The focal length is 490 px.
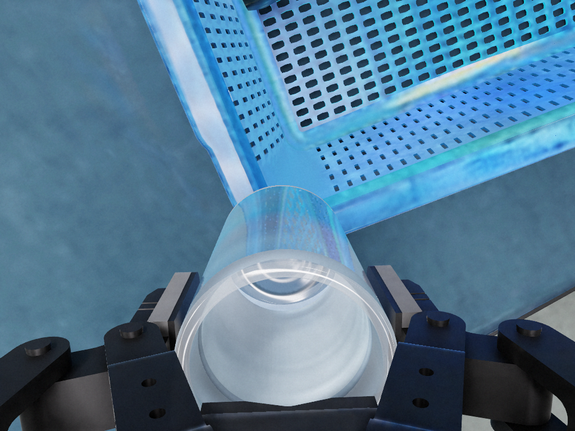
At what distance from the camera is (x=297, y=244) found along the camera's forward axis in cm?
12.5

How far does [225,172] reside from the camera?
237 mm

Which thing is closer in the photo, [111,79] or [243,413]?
[243,413]

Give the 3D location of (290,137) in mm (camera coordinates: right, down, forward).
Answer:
(2, -51, 324)

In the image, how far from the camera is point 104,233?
13.40 inches

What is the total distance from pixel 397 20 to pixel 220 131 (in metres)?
0.15

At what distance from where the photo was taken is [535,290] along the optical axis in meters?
0.37

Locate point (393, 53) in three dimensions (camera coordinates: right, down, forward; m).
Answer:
(0.070, -0.107, 0.322)

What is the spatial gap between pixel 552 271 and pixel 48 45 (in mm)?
386

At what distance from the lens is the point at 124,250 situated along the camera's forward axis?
13.57 inches

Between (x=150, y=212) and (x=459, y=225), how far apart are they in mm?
221

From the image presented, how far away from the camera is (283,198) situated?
0.595ft

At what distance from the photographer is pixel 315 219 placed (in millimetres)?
158

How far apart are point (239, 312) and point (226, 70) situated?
12.1 cm

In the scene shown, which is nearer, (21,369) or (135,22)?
(21,369)

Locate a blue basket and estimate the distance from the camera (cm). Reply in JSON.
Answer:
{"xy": [370, 207], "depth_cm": 24.7}

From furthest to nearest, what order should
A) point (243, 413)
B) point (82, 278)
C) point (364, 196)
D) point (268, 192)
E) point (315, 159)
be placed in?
point (82, 278)
point (315, 159)
point (364, 196)
point (268, 192)
point (243, 413)

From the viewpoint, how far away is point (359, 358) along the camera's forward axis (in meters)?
0.14
